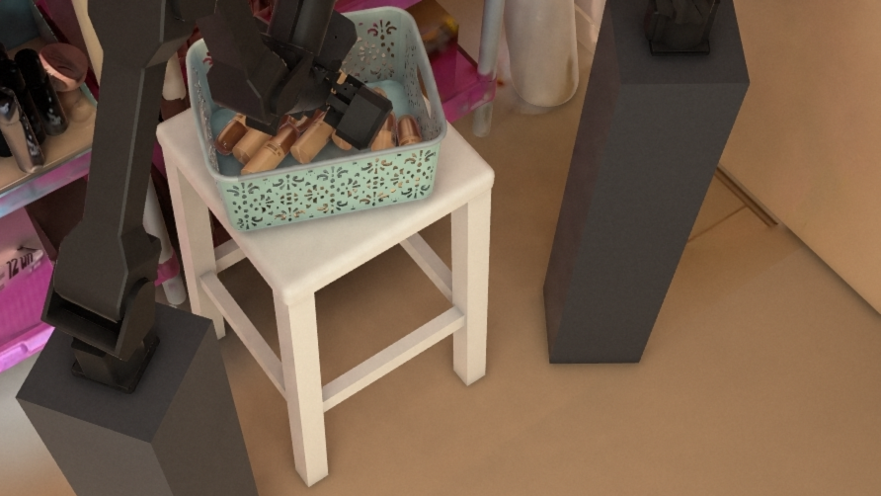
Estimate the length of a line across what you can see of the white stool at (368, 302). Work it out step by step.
True size ≈ 43.8 cm
Endpoints: (188, 294), (486, 308)
Size in the image = √((486 - 188)² + (308 - 294)²) = 298 px
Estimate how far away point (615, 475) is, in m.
1.713
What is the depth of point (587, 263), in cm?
155.3
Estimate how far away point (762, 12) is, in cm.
170.2
